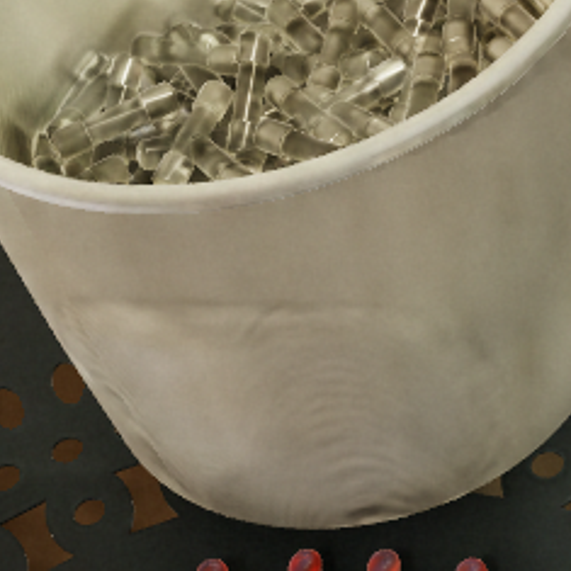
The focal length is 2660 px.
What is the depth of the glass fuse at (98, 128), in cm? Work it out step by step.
Physical span ≈ 2.0 cm
Endpoints: (56, 148), (174, 94)
Apparent span = √((174 - 56)² + (148 - 94)²) = 130 px
Depth = focal length · physical span / apparent span = 2660 · 2.0 / 130 = 40.9 cm
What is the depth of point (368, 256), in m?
0.351
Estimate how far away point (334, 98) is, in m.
0.411
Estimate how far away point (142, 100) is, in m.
0.412
